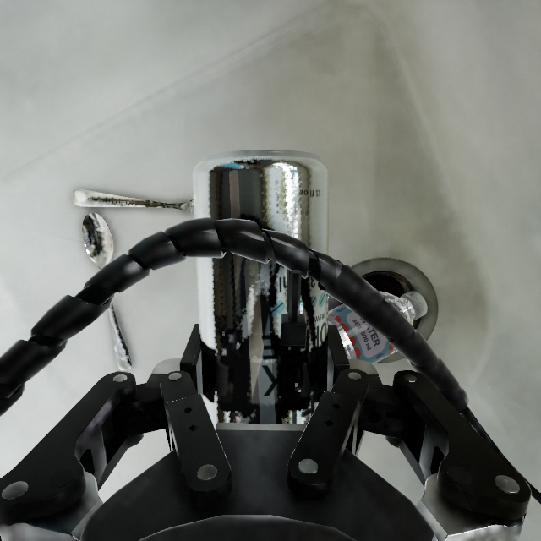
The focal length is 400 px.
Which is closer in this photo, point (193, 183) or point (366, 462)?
point (193, 183)

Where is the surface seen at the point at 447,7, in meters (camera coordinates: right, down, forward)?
(0.119, -0.177, 0.268)

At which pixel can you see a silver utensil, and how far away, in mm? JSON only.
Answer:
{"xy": [110, 201], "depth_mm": 391}

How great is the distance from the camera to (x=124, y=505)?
0.099m

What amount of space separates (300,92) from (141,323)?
283mm

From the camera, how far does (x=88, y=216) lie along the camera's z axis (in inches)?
15.61

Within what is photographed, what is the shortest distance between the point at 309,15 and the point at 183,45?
124 mm

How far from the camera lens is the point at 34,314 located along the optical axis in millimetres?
426

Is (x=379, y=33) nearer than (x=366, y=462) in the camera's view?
Yes

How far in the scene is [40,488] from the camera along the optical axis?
10.1cm

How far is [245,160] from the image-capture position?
14.2 centimetres

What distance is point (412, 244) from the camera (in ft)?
1.310

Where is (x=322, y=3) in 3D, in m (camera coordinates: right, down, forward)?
(0.045, -0.229, 0.342)

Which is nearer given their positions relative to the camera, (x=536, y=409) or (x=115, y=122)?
(x=536, y=409)

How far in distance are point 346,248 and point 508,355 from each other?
0.592 feet

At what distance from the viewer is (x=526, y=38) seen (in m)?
0.218

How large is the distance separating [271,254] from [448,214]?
31.3 centimetres

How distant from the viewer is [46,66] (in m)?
0.242
